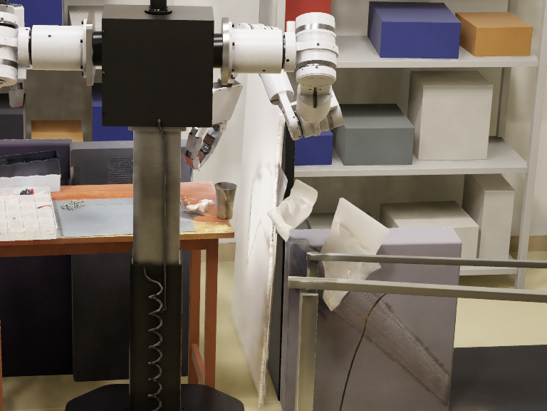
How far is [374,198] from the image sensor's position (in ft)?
19.538

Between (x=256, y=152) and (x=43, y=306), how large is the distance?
0.884 m

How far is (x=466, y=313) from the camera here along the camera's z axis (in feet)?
18.078

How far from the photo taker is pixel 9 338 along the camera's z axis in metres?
4.854

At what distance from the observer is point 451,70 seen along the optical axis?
5813 millimetres

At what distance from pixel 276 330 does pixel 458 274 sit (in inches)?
25.48

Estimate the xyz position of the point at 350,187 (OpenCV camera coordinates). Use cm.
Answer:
(31.4, -7.4, 592.1)

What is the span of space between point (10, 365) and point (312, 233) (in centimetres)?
115.6

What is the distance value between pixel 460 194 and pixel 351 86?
675mm

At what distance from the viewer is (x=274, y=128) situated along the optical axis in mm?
4609

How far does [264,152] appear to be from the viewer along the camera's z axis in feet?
15.674

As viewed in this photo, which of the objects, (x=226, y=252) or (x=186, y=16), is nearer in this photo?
(x=186, y=16)

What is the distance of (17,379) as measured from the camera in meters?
4.908

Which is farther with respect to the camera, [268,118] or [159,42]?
[268,118]

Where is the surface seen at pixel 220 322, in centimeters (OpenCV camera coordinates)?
(-19.8, 43.4, 538.3)

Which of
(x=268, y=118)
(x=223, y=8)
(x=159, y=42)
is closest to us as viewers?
(x=159, y=42)

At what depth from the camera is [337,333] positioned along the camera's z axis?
4.595 m
